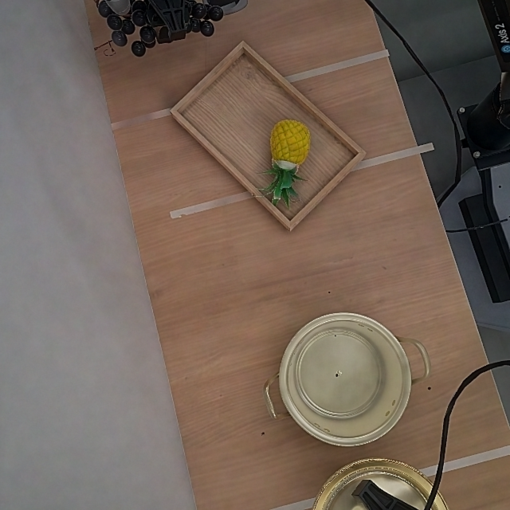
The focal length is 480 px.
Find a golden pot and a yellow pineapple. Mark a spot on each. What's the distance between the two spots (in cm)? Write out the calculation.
Golden pot: at (345, 370), depth ≈ 67.5 cm
Yellow pineapple: at (292, 154), depth ≈ 66.5 cm
Gap across the image ≈ 31.3 cm
Depth gap = 67.5 - 66.5 = 1.0 cm
Total distance = √(gap across the image² + depth gap²) = √(31.3² + 1.0²) = 31.3 cm
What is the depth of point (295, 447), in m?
0.665
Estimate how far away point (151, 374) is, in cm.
60.9
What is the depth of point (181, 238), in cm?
71.7
